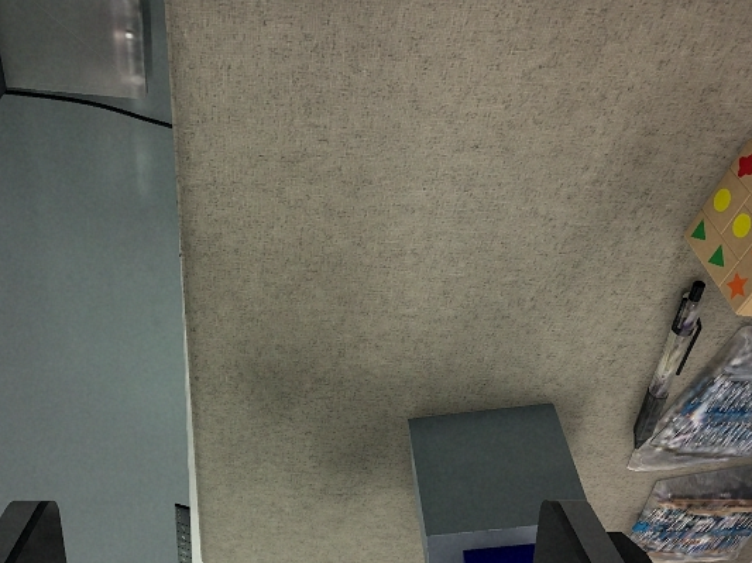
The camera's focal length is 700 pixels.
### left/right + up/down from the gripper axis to the spot at pixel (422, 131)
Answer in inches. Answer in a sentence.
That's 1.9in to the right and 1.8in up.

### Where along the depth axis is the grey block at (484, 494), counting from the camera (inches)? Answer in a sentence.
The grey block at (484, 494) sits about 15.3in away.

### Teleop check — nudging the hand 17in forward, would it still be short of the spot at pixel (517, 316)? (Y/N)
N.

### Depth reading at the pen at (653, 402) (inches)? Tell me briefly.
Roughly 16.2in.

### how far from the spot at pixel (670, 270) are the gripper tips right now
Answer in inches. Tell me briefly.
11.5in, roughly.

